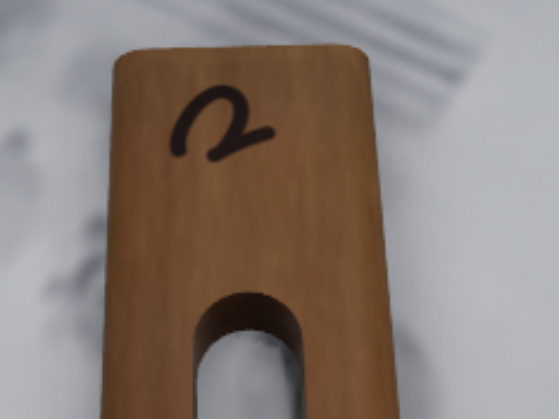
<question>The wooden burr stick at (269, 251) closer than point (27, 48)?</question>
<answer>yes</answer>
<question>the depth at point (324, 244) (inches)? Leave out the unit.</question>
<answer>5.2</answer>
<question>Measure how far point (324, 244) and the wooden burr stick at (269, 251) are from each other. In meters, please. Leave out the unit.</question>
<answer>0.006</answer>
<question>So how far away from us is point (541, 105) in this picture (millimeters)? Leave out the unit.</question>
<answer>151</answer>
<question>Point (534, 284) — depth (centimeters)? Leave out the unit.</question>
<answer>13.9</answer>
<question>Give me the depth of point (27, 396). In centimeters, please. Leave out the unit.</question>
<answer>13.3</answer>
